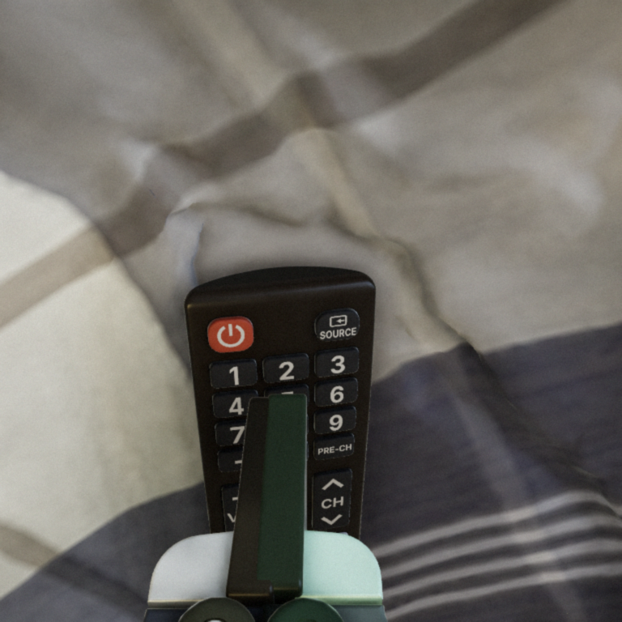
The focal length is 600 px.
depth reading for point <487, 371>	14.9 cm
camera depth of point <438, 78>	11.4 cm
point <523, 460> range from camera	16.7 cm
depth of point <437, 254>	13.4 cm
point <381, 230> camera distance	13.4 cm
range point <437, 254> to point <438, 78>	3.8 cm
